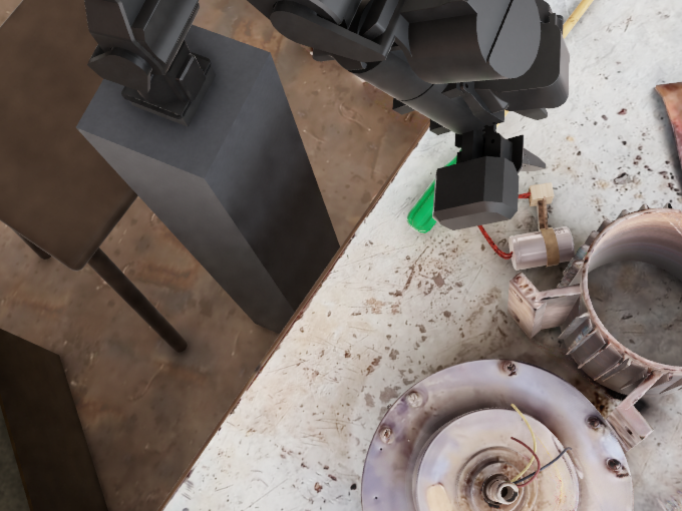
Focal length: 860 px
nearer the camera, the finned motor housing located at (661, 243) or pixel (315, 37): pixel (315, 37)
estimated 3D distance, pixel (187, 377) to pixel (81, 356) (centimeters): 21
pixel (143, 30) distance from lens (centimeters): 65
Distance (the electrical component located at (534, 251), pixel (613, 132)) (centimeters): 14
